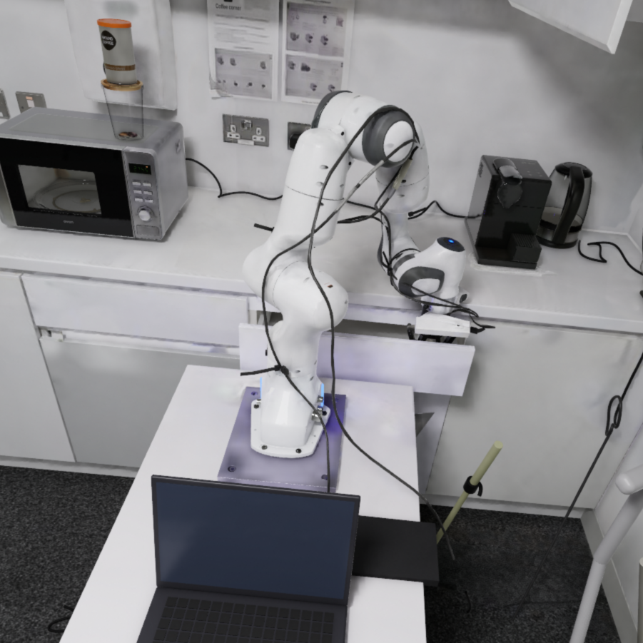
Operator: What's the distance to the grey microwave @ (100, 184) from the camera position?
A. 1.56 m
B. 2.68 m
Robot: A
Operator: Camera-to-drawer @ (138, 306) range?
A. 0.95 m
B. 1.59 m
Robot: B
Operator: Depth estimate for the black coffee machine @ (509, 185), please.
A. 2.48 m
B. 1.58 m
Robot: B
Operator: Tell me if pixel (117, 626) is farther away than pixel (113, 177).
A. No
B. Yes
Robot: A
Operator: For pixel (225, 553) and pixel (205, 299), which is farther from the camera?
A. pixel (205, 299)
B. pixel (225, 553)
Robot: A
